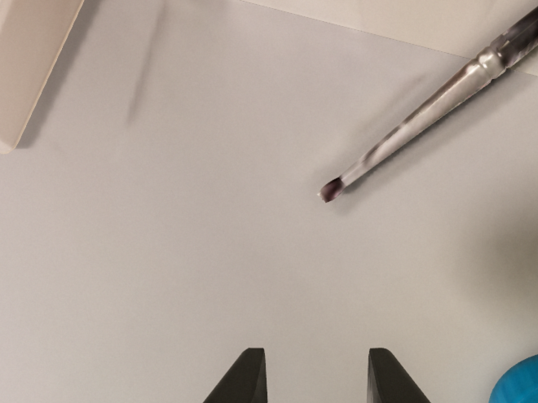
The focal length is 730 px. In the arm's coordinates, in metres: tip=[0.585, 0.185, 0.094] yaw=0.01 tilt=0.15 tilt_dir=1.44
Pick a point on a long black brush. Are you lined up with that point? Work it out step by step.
Long black brush: at (483, 74)
Going straight down, the gripper lands at: (312, 251)
Gap right in the image ≈ 0.032 m
Gap up in the image ≈ 0.041 m
Image right, in the arm's axes = (cos(yaw), sin(yaw)) = (cos(0.01), sin(0.01)) = (1.000, 0.010)
Image up, in the arm's axes = (-sin(yaw), cos(yaw)) = (-0.010, 1.000)
Move = gap right * image right + gap up * image up = 0.032 * (1.000, 0.010) + 0.041 * (-0.010, 1.000) = (0.032, 0.041) m
Target = tip + move = (0.585, 0.185) + (0.032, 0.041) = (0.617, 0.226) m
Length of the move = sqrt(0.032^2 + 0.041^2) = 0.052 m
Lined up (within 0.02 m)? 0.052 >= 0.02, so no
